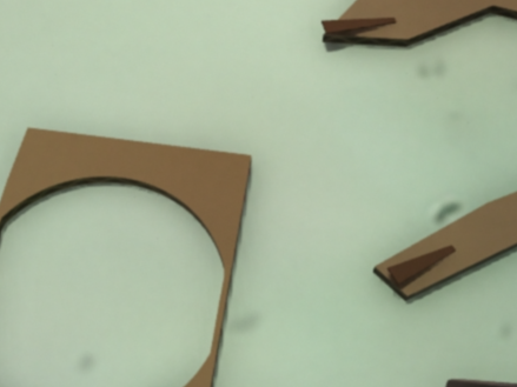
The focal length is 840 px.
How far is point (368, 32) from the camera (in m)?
0.192
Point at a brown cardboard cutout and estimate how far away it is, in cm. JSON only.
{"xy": [53, 167], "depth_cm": 17.9}
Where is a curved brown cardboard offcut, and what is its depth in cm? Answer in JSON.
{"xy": [504, 214], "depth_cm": 17.1}
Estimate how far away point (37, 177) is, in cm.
17.8
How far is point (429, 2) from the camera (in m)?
0.195
